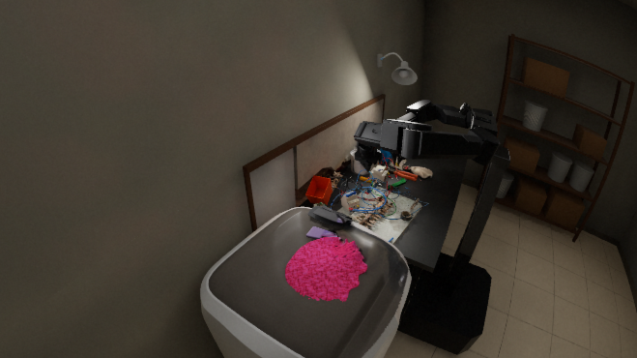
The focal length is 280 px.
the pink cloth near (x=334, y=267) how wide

9.3 inches.

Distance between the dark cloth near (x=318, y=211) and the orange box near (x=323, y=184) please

14.0 inches.

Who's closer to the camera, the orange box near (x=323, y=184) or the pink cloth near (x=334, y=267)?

The pink cloth.

